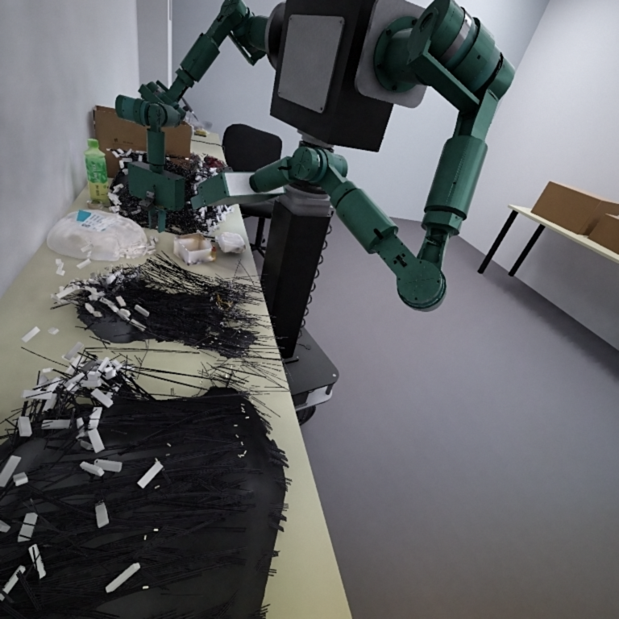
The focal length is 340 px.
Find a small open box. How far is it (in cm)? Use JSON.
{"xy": [192, 247], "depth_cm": 112.4}
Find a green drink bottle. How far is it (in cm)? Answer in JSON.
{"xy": [99, 163], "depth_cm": 117.3}
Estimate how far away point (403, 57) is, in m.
0.584
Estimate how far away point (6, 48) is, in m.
0.741
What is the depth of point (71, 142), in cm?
117.0
